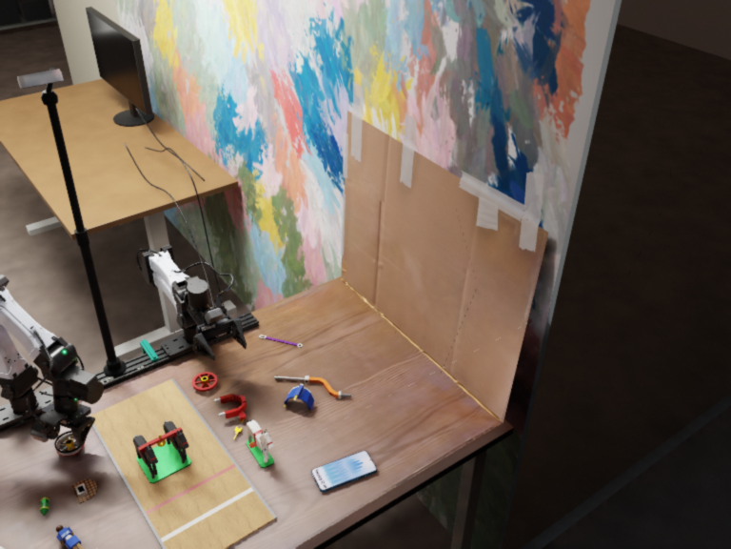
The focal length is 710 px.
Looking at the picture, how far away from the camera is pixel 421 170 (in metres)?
1.925

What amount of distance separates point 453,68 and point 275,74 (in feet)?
3.121

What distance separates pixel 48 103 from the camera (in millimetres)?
1600

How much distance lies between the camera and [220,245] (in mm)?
3581

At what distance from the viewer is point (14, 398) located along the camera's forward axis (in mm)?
1866

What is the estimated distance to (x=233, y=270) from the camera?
353.9 cm

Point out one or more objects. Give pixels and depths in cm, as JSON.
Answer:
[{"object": "white horse", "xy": [260, 446], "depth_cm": 178.1}, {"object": "phone", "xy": [335, 477], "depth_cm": 178.3}, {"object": "checkered floor panel", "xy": [86, 494], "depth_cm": 174.2}, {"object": "red curved toy", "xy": [242, 400], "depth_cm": 196.4}]

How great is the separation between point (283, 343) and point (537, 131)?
1053mm

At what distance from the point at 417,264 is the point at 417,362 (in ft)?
0.994

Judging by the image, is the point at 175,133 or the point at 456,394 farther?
the point at 175,133

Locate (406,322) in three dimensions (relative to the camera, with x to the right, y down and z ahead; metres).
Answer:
(0.129, 0.150, 2.210)

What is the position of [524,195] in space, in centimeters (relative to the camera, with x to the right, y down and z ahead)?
(36.9, -18.2, 163.9)

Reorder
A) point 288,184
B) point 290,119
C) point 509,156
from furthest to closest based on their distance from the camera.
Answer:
point 288,184, point 290,119, point 509,156

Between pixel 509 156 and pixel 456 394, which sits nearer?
pixel 509 156

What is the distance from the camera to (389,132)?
200.7 centimetres

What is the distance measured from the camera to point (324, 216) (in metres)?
2.520

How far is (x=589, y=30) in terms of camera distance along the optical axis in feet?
4.409

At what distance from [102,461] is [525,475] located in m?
1.620
